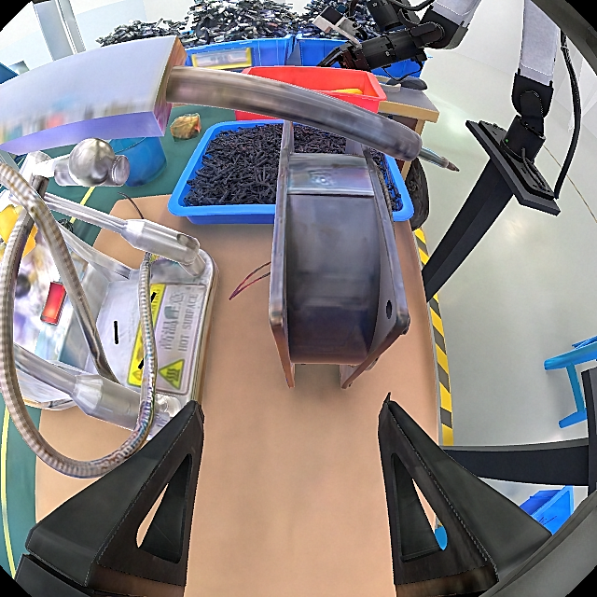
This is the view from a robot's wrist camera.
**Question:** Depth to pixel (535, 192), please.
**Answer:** 10.9 in

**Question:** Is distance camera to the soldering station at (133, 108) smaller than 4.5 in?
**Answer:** yes

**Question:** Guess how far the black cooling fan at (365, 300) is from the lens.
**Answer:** 3.5 in

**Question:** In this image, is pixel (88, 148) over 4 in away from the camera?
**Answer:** no

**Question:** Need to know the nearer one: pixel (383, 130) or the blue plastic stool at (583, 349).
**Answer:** pixel (383, 130)

